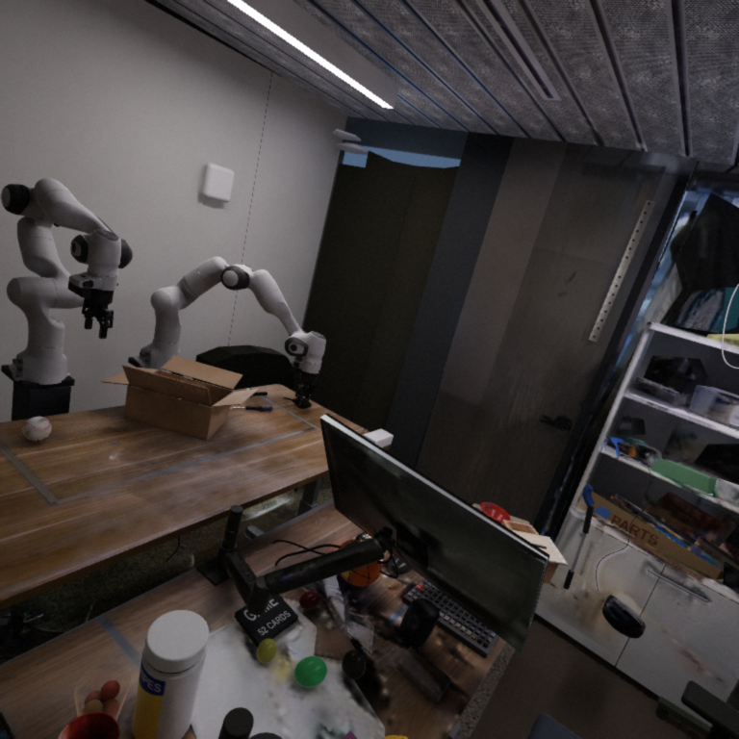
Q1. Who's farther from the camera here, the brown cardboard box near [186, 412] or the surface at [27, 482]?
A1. the brown cardboard box near [186, 412]

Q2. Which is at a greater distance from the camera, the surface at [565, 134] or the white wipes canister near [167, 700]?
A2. the surface at [565, 134]

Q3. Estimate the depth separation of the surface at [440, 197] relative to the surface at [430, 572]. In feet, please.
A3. 6.3 feet

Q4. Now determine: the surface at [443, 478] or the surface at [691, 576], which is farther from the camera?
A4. the surface at [443, 478]

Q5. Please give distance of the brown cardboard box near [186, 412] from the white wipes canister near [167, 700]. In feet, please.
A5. 3.3 feet

